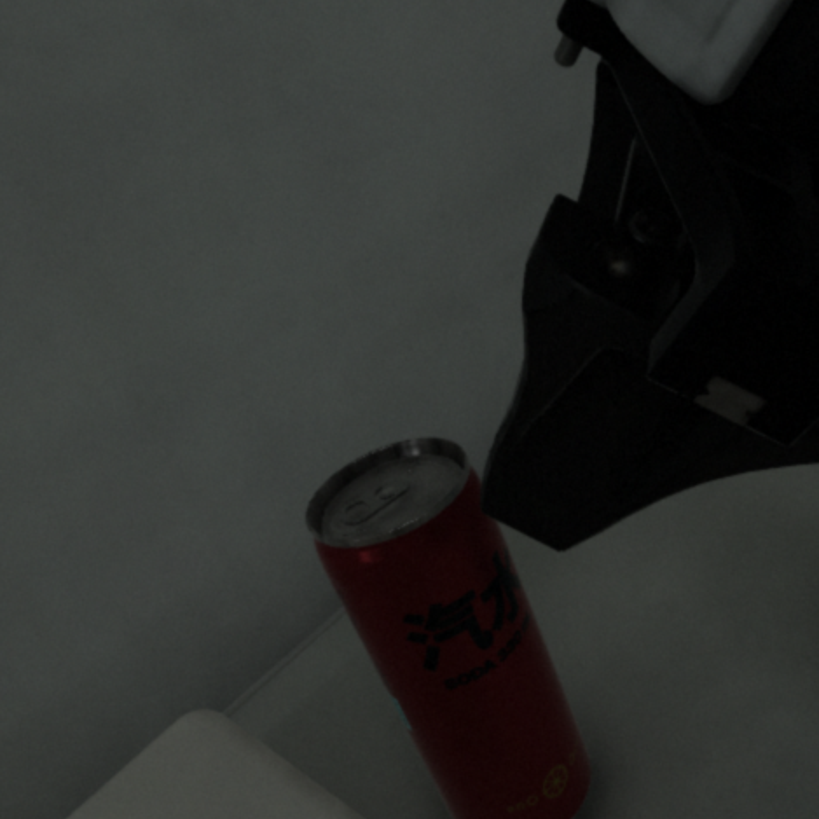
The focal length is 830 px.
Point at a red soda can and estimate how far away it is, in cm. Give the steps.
Pixel: (430, 652)
Edge pixels: (384, 684), (532, 610)
Size in pixels = √((532 - 384)² + (684 - 610)²) = 165 px
True size ≈ 5.4 cm
Depth = focal length · true size / size in pixels = 830 · 5.4 / 165 = 27.2 cm
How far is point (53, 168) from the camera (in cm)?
34.5
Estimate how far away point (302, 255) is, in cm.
42.7
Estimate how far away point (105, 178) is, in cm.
35.9
